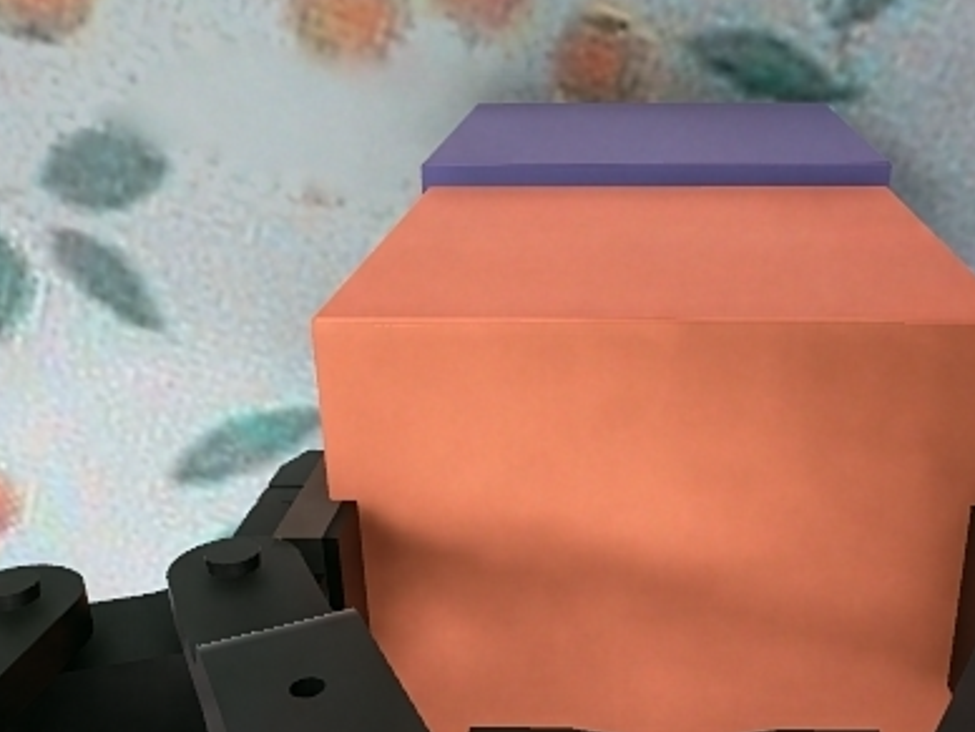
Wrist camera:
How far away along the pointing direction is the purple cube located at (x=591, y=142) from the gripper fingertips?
2.4 in
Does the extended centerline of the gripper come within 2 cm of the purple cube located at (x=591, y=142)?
no
